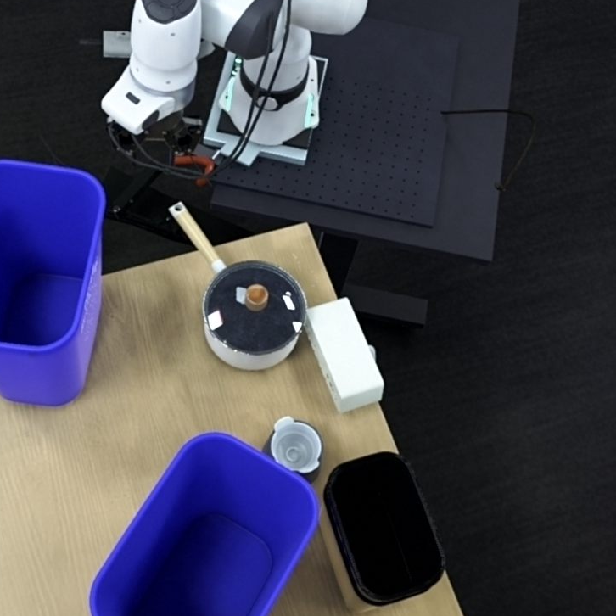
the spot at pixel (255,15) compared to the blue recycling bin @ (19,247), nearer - The spot at pixel (255,15).
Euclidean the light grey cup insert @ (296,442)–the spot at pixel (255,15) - 0.67 meters.
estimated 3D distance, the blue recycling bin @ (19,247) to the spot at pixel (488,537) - 1.31 meters.
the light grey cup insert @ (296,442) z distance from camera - 1.58 meters.
